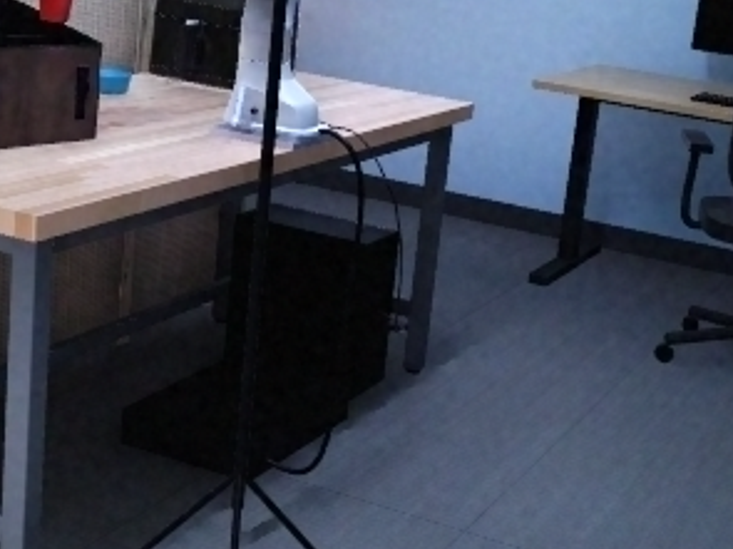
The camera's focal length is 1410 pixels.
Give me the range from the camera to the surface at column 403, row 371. ~403 centimeters
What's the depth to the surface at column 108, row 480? ~316 centimeters
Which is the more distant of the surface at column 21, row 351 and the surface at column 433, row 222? the surface at column 433, row 222
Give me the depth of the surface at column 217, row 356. ~400 centimeters
